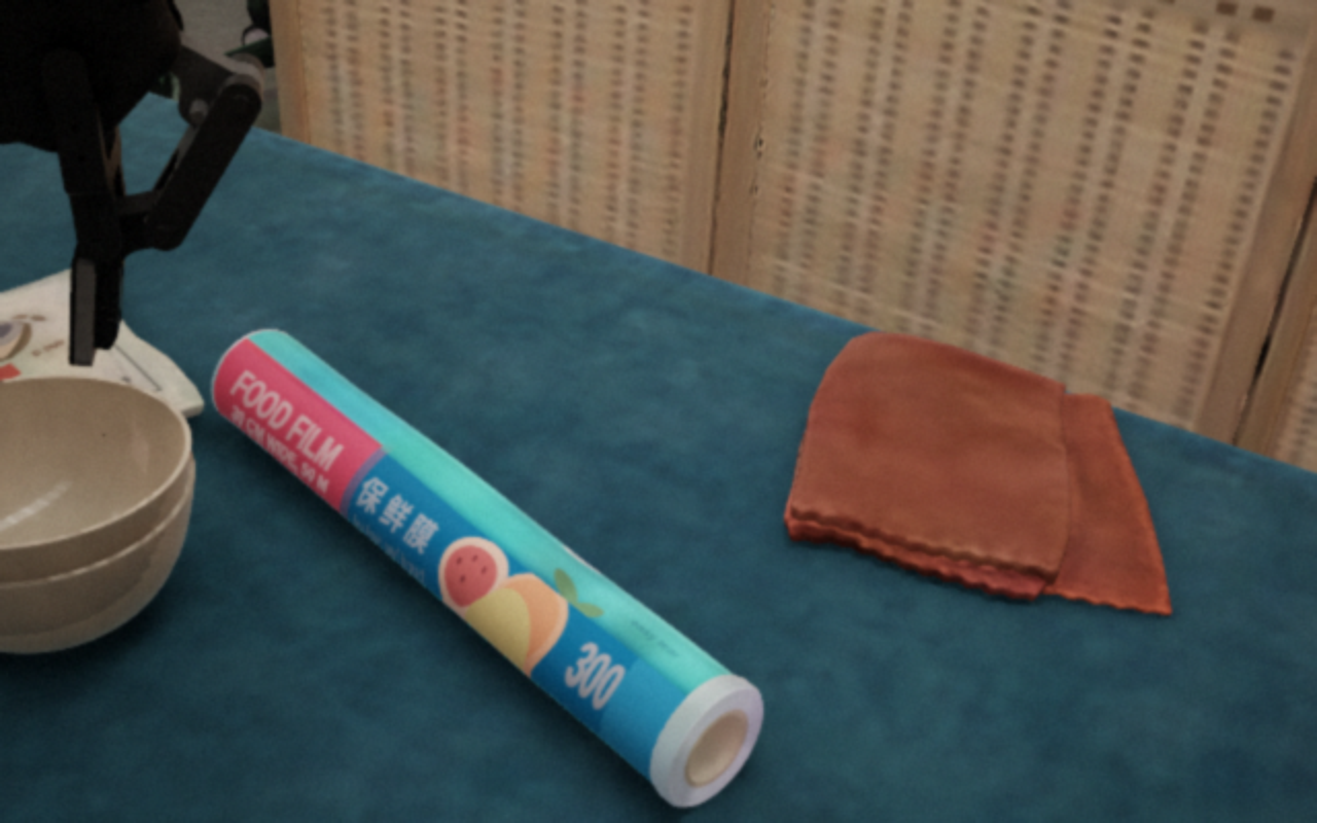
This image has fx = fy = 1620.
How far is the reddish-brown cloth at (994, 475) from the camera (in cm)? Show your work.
Physical size ≈ 16.0 cm
Endpoints: (806, 425), (1151, 518)
Apparent size = √((1151 - 806)² + (518 - 425)²) = 357 px
Depth = focal length · physical size / apparent size = 1620 · 16.0 / 357 = 72.6 cm
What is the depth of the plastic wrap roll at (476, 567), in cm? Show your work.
Physical size ≈ 4.7 cm
Endpoints: (444, 604), (524, 512)
Apparent size = √((524 - 444)² + (604 - 512)²) = 122 px
Depth = focal length · physical size / apparent size = 1620 · 4.7 / 122 = 62.4 cm
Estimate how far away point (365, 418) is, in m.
0.679
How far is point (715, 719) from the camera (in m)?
0.558
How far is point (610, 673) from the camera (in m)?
0.572
